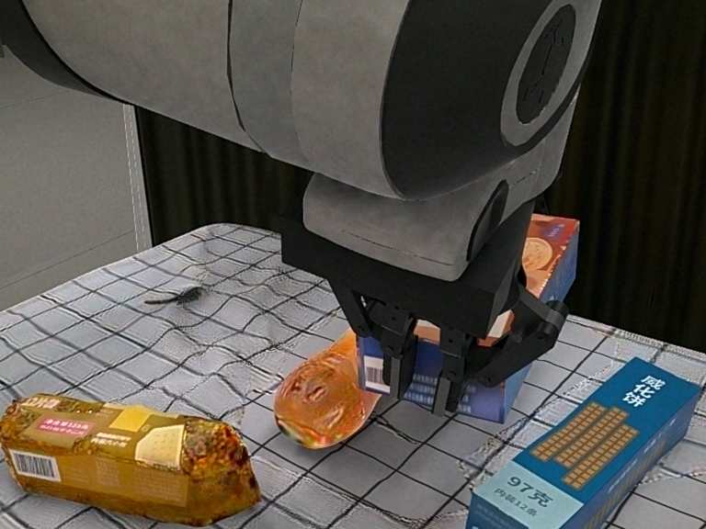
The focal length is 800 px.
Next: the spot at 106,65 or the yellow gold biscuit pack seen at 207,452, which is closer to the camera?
the spot at 106,65
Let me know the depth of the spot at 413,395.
~19.1 inches
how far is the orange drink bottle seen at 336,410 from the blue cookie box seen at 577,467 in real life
~6.5 inches
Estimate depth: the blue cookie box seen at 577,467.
~19.2 inches
